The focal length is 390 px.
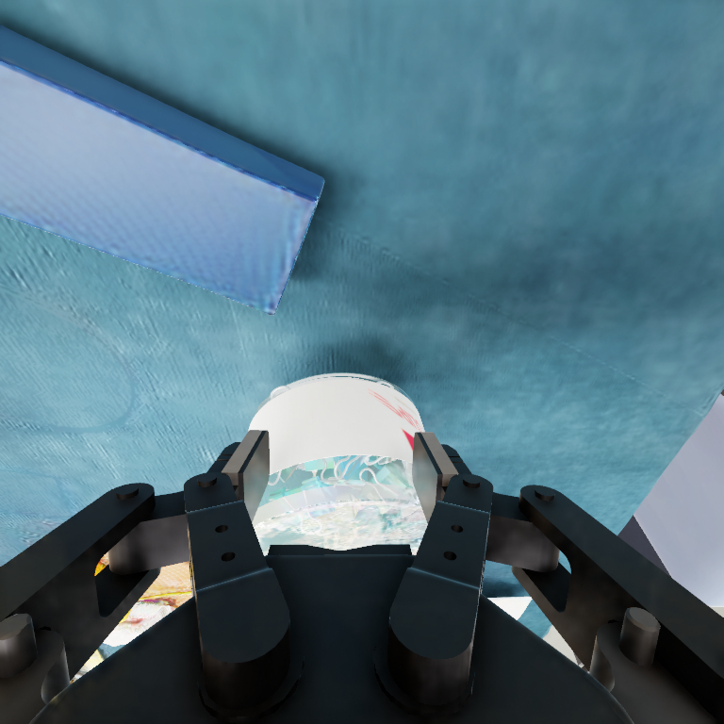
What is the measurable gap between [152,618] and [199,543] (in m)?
0.46

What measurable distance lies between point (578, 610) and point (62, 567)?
106 millimetres

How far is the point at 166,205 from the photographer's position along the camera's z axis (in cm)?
13.8

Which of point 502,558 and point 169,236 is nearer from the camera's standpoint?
point 502,558

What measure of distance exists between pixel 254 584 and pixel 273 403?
0.13 m

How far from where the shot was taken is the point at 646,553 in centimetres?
61.2

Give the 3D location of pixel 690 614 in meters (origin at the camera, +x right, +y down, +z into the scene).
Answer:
(0.058, 0.044, 0.068)

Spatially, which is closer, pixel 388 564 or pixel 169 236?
pixel 388 564

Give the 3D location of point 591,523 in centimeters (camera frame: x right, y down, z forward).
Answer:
(5.5, 3.9, 9.3)

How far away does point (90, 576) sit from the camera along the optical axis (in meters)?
0.08

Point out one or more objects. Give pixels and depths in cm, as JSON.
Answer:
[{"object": "blue long box", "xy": [180, 177], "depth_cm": 13.3}]

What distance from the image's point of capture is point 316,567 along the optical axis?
0.08m

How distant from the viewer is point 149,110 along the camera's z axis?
0.14m

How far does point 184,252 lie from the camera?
0.15 metres

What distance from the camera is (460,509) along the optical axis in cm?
8.8

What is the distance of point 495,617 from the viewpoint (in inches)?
2.64

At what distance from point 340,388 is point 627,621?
0.13 metres

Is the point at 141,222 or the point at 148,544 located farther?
the point at 141,222
